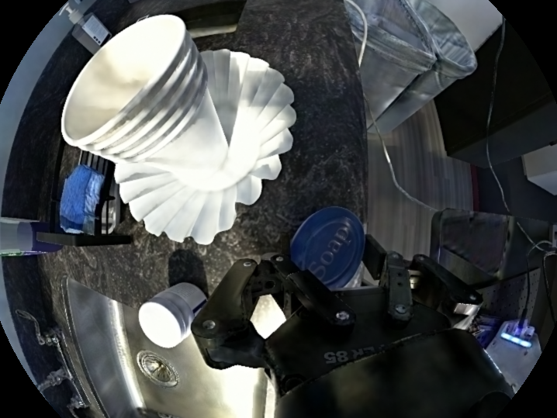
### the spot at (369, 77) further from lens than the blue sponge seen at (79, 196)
yes

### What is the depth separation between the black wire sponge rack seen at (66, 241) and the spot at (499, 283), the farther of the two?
about 0.103 m

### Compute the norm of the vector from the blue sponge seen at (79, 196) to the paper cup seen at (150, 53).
about 0.149 m

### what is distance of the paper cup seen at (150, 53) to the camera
about 0.095 m

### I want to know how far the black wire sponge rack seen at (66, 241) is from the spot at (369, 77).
about 0.853 m

